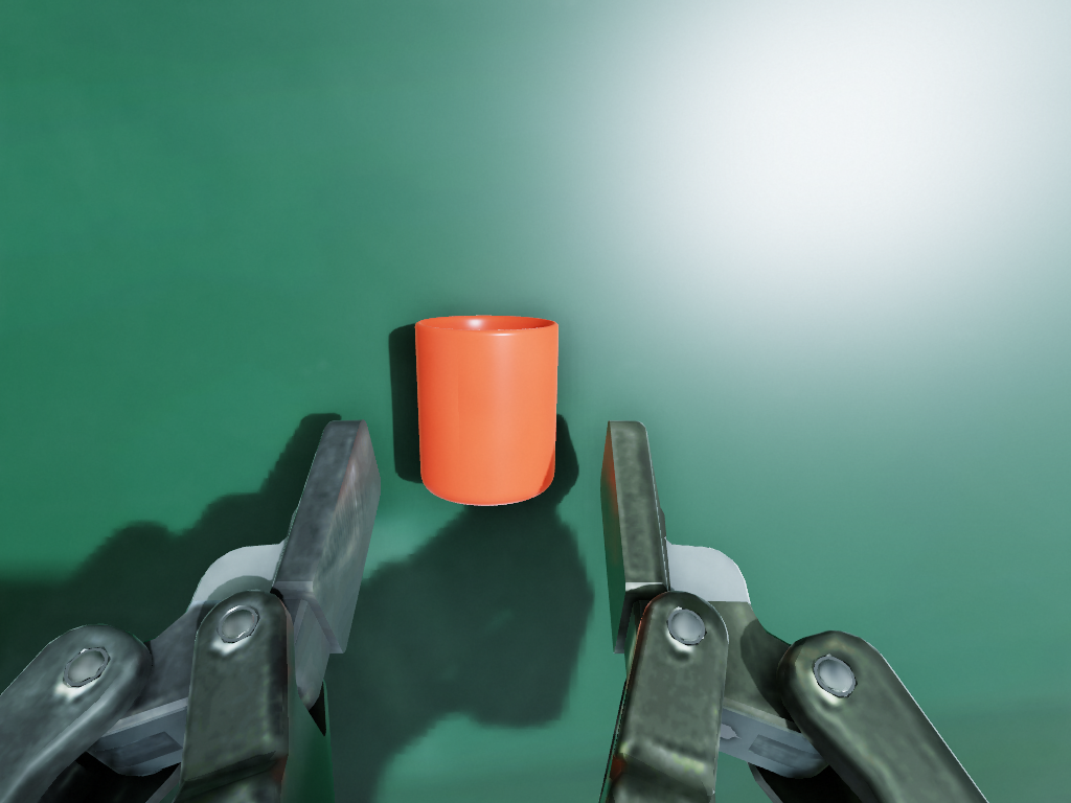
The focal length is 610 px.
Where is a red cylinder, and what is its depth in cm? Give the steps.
Position in the image: (509, 448)
Edge pixels: (418, 410), (556, 410)
Span in the image = 556 - 418 = 138 px
True span ≈ 2.8 cm
Depth = focal length × true span / span in the image = 610 × 2.8 / 138 = 12.4 cm
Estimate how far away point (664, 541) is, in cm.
9.8
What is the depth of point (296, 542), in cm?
9.5
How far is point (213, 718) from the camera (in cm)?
7.3
